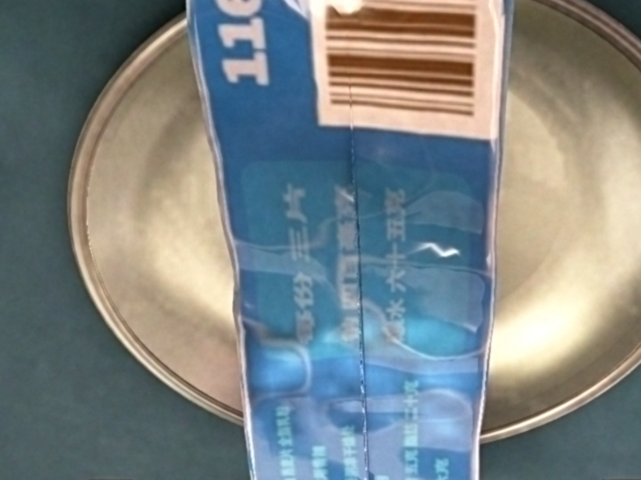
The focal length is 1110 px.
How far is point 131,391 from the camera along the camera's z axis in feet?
0.960

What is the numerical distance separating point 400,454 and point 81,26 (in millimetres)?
105

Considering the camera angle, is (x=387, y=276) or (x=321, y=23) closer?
(x=321, y=23)

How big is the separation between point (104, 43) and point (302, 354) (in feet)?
0.258

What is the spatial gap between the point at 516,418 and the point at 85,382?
11.1 cm

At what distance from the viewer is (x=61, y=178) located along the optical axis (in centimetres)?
24.8

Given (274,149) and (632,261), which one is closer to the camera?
(274,149)

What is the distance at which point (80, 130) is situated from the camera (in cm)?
23.9

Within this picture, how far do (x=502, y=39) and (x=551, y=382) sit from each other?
137 mm

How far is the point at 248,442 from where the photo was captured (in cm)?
20.8

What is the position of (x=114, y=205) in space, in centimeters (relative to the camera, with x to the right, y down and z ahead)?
(-4.4, -0.7, 23.9)

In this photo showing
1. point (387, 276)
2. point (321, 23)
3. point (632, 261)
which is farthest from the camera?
point (632, 261)

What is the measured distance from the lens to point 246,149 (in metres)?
0.167

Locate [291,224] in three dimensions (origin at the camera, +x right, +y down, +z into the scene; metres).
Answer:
(-0.005, -0.002, 0.175)

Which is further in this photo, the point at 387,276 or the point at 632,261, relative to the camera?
the point at 632,261

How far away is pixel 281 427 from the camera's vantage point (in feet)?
0.673

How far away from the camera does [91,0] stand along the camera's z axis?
0.718 ft

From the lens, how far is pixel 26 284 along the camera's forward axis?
26.9 cm

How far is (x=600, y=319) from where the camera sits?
0.847ft

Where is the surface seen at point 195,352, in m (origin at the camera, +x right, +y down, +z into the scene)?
(-0.030, 0.027, 0.267)

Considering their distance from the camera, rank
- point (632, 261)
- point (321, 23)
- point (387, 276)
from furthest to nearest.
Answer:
1. point (632, 261)
2. point (387, 276)
3. point (321, 23)

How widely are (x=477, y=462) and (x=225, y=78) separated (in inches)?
3.63

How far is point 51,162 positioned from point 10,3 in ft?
0.127
